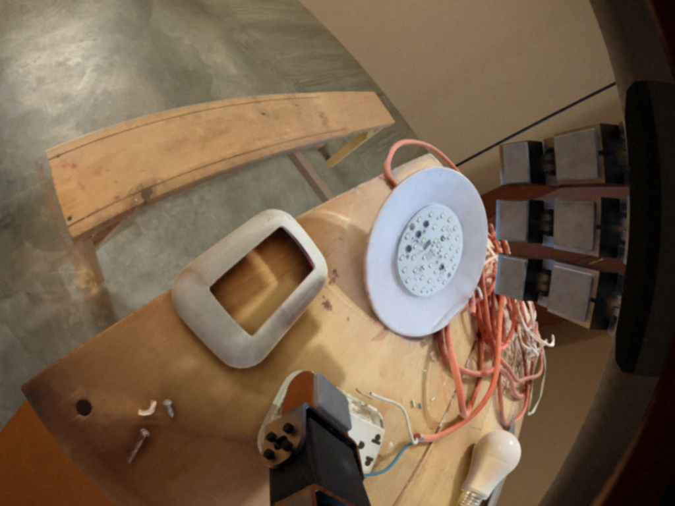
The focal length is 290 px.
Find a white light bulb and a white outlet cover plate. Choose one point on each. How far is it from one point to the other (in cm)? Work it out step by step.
White light bulb: at (482, 479), depth ~ 22.1 cm
White outlet cover plate: at (188, 304), depth ~ 13.3 cm
Offset in the image plane ~ 31.5 cm
Depth offset = 22.1 - 13.3 = 8.8 cm
Total distance = sqrt(offset in the image plane**2 + depth offset**2) = sqrt(31.5**2 + 8.8**2) = 32.7 cm
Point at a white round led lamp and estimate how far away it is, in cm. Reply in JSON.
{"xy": [437, 261], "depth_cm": 25.7}
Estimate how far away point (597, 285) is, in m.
0.11
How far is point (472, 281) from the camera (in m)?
0.28
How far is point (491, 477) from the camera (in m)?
0.22
